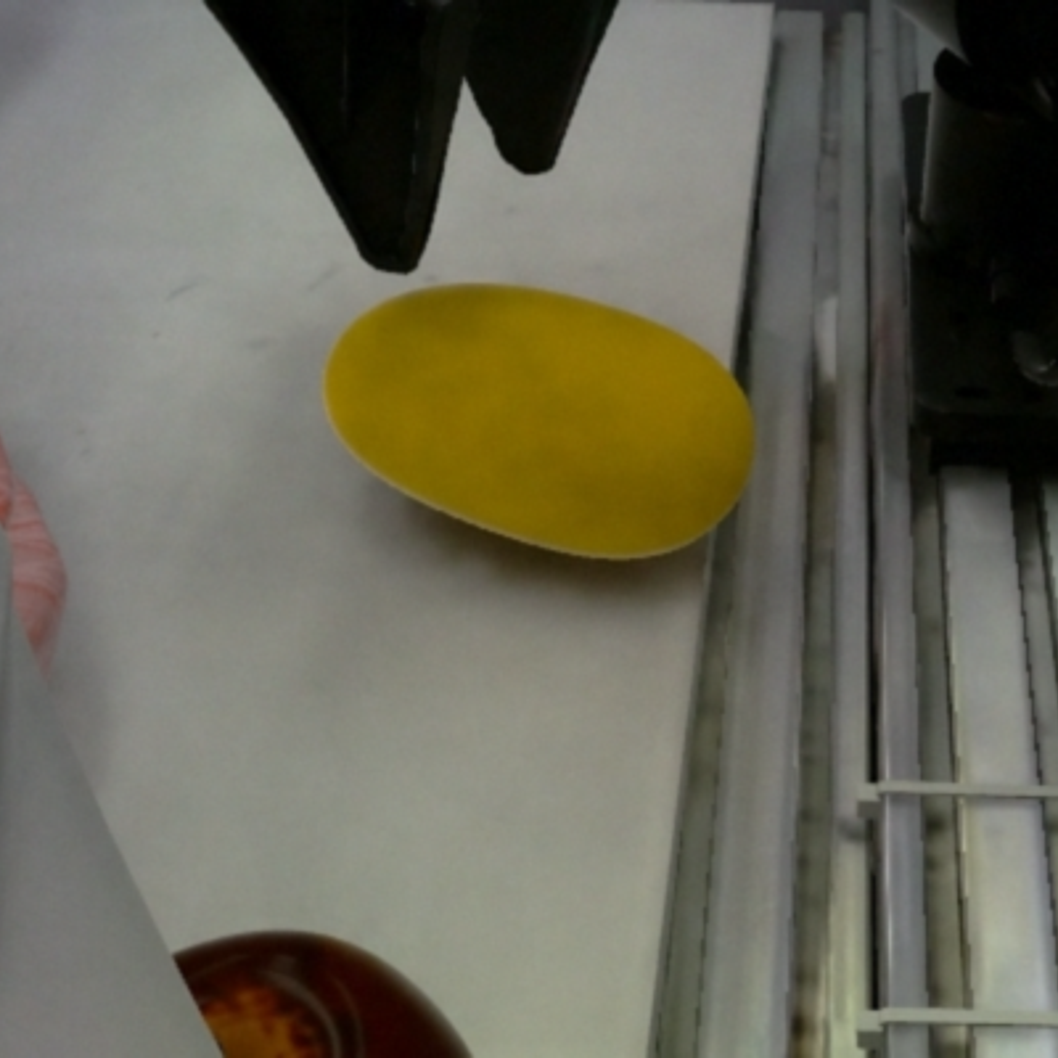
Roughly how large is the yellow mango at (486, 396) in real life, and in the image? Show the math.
Physical size ≈ 11.9 cm
Edge pixels: (333, 345), (745, 483)
Size in the image = √((745 - 333)² + (483 - 345)²) = 434 px
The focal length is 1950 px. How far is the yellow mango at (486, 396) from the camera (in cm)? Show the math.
Distance = focal length × physical size / size in the image = 1950 × 11.9 / 434 = 53.5 cm
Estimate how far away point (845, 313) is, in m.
0.683
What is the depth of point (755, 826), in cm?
49.7
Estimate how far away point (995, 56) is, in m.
0.556
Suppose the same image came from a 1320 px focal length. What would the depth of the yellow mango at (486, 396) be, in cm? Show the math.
Distance = focal length × physical size / size in the image = 1320 × 11.9 / 434 = 36.2 cm
